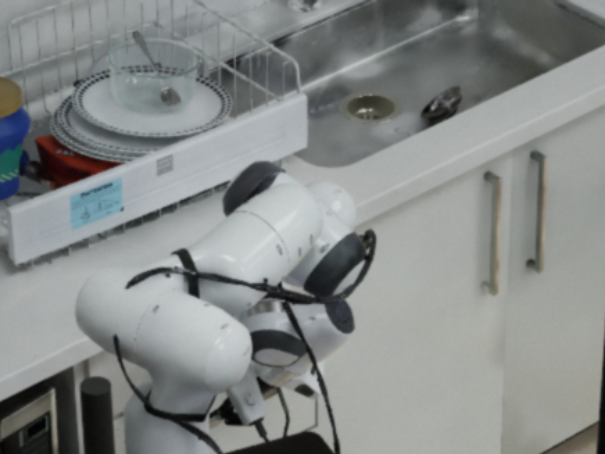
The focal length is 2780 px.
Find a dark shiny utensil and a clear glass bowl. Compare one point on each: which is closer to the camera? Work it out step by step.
Dark shiny utensil: pixel (430, 113), depth ~ 497.1 cm
Clear glass bowl: pixel (132, 89), depth ~ 451.0 cm
Comparison: 451.0 < 497.1
Answer: clear glass bowl
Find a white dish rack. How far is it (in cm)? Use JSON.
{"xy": [276, 139], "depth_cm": 449.8}
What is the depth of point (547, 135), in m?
4.770
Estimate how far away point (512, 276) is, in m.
4.881
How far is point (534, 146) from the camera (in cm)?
476.0
